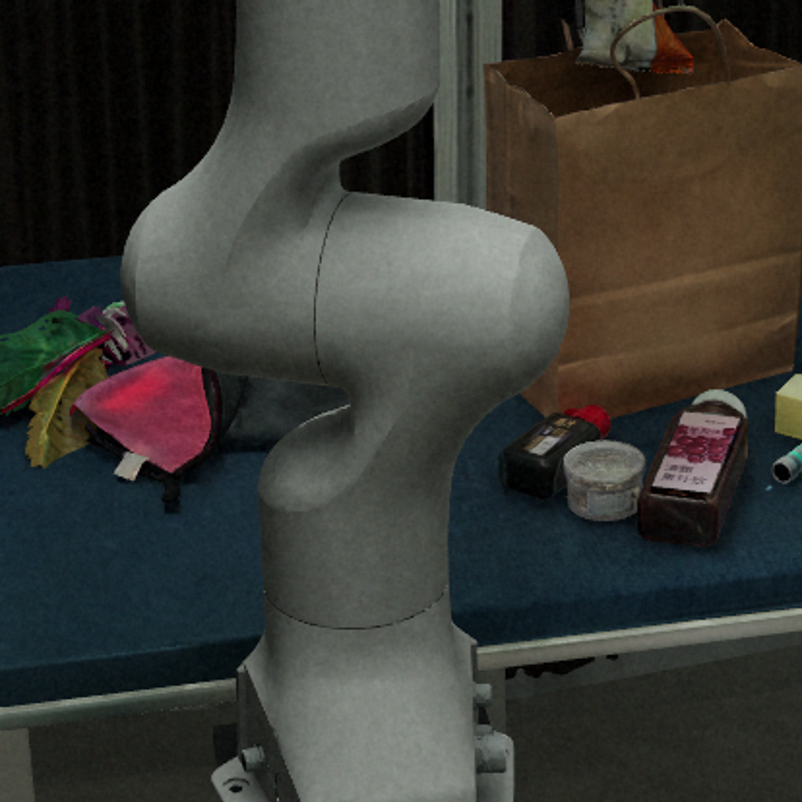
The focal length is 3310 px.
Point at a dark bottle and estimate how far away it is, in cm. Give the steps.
Location: (713, 442)
Opposite edges: (655, 460), (735, 490)
Size in pixels = sqrt((735 - 655)^2 + (490 - 460)^2) = 85 px
Physical size ≈ 6.1 cm
Depth = focal length * physical size / size in pixels = 3310 * 6.1 / 85 = 237.5 cm
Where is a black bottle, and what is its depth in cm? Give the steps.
Location: (525, 463)
Opposite edges: (507, 488), (592, 424)
Size in pixels = sqrt((592 - 507)^2 + (488 - 424)^2) = 106 px
Physical size ≈ 8.0 cm
Depth = focal length * physical size / size in pixels = 3310 * 8.0 / 106 = 249.8 cm
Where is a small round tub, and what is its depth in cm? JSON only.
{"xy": [611, 502], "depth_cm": 231.4}
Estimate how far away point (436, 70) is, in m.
1.799
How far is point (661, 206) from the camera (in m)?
2.397
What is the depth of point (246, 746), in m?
2.019
